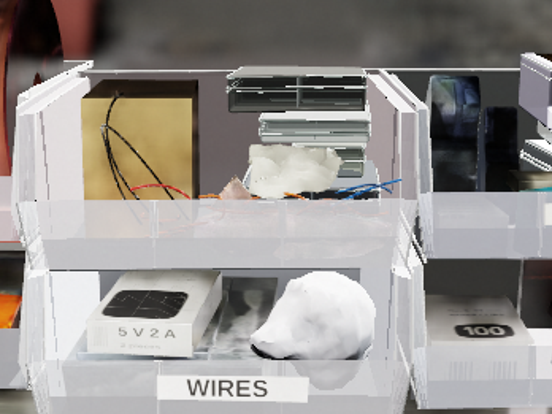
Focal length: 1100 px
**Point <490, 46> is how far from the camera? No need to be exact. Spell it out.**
forty-two inches

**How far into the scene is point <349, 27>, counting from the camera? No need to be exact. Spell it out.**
forty-two inches

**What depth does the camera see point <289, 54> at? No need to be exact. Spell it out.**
forty-three inches

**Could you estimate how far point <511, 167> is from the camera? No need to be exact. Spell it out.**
thirty-seven inches

